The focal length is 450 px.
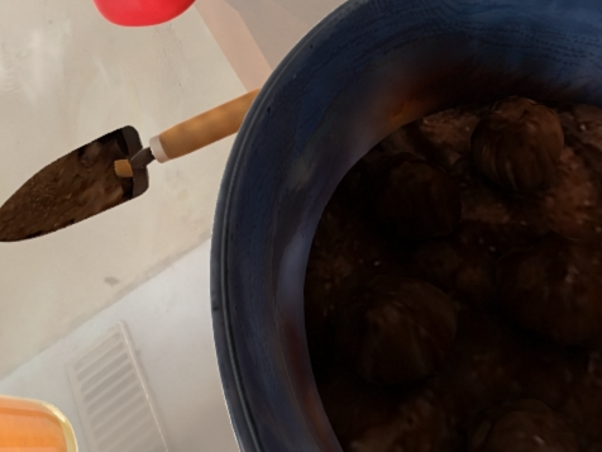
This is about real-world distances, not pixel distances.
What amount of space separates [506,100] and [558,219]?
0.136ft

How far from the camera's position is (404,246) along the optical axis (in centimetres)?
15.3

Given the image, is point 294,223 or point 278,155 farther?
point 294,223

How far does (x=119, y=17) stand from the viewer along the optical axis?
0.337 m

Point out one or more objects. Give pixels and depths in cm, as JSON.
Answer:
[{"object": "wooden handled trowel", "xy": [101, 184], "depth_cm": 28.3}, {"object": "soil clod", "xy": [522, 131], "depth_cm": 13.9}]

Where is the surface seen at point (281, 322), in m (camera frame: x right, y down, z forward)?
(-0.006, 0.022, 0.124)

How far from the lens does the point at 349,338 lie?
0.130m

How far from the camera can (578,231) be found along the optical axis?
14.6cm

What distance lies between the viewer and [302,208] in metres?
0.146

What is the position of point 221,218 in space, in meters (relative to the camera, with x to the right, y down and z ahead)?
(-0.017, -0.003, 0.093)

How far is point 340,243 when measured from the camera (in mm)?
157

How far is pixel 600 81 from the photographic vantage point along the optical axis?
0.151 m

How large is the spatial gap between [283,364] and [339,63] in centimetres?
8.1

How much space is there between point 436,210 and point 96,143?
0.242 meters

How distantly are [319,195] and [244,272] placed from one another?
6.3cm

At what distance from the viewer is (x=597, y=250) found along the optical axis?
0.125m
